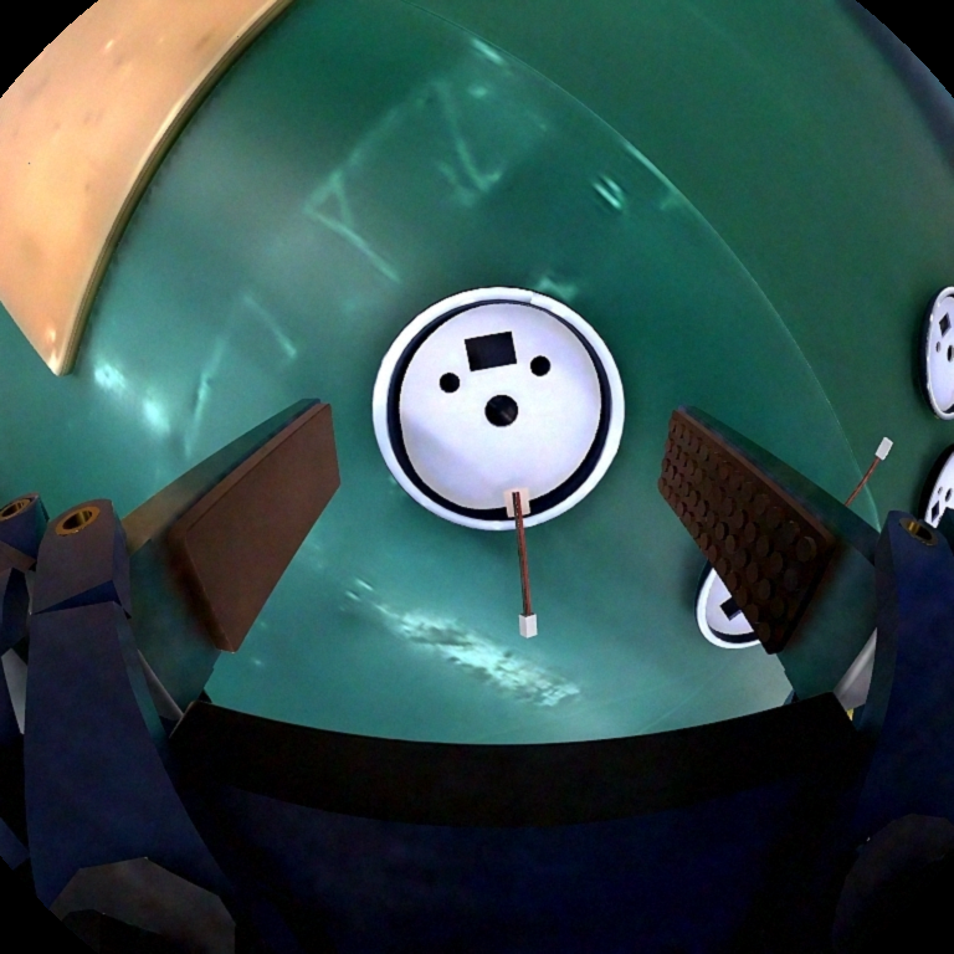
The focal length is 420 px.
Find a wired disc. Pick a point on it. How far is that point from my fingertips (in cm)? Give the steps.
Where the fingertips would meet: at (499, 428), depth ≈ 10.1 cm
Wired disc: at (447, 463), depth ≈ 11.3 cm
Ahead = object depth - fingertip depth = 11.3 - 10.1 = 1.2 cm
Right of the fingertips ≈ -1.3 cm
Down from the fingertips ≈ 0.8 cm
Straight-line distance = sqrt(ahead^2 + right^2 + down^2) = sqrt(1.2^2 + (-1.3)^2 + 0.8^2) = 1.9 cm
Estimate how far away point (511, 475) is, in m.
0.11
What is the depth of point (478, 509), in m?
0.12
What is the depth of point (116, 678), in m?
0.02
